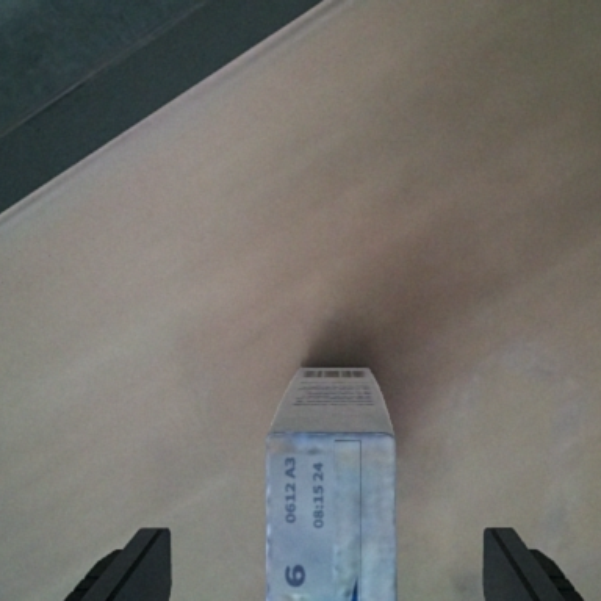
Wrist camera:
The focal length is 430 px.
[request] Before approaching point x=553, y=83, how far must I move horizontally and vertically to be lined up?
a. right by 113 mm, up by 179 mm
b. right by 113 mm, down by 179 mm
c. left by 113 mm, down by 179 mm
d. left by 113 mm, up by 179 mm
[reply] a.
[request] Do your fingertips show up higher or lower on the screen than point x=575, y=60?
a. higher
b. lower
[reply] b.
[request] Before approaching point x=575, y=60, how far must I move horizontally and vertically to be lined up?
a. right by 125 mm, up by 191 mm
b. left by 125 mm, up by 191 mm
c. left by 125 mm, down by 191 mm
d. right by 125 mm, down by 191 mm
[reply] a.
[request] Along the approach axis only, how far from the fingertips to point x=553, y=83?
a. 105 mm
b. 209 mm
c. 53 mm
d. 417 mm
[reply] a.
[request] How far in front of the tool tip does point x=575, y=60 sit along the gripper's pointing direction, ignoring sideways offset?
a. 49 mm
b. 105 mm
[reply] b.
